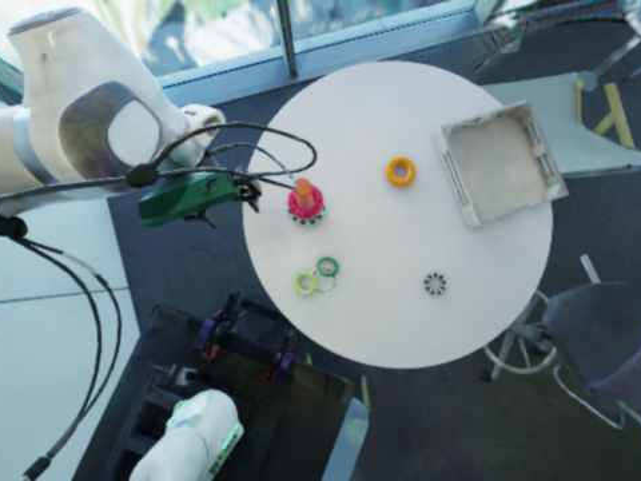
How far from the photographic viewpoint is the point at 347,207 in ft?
2.496

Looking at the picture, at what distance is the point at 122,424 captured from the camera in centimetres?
75.9

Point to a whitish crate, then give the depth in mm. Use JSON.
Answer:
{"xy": [478, 156], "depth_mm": 768}

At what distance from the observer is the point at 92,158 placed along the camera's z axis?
0.799 ft

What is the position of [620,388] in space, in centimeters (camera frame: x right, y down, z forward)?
(120.1, 58.7, 98.0)

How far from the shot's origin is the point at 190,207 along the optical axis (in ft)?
1.184

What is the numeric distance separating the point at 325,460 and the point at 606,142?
6.708 feet

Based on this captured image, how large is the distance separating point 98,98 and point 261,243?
20.52 inches

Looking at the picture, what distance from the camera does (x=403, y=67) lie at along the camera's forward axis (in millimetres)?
806

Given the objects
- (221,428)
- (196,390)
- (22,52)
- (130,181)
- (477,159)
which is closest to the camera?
(130,181)

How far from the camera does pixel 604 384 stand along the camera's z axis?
982 millimetres

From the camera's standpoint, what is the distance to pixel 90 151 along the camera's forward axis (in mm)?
241

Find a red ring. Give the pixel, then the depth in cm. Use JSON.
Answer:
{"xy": [317, 198], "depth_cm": 68.2}

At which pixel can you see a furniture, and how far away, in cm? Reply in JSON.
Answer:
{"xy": [549, 92], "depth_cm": 150.2}

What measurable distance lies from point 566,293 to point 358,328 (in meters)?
0.967

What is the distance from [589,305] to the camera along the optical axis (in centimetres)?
101.4

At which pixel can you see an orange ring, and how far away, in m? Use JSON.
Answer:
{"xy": [391, 175], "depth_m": 0.744}

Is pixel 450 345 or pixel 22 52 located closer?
pixel 22 52

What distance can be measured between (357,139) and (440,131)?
0.782 ft

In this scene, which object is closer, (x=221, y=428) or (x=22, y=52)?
(x=22, y=52)

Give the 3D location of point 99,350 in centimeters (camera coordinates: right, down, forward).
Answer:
(-33.9, 17.1, 43.1)
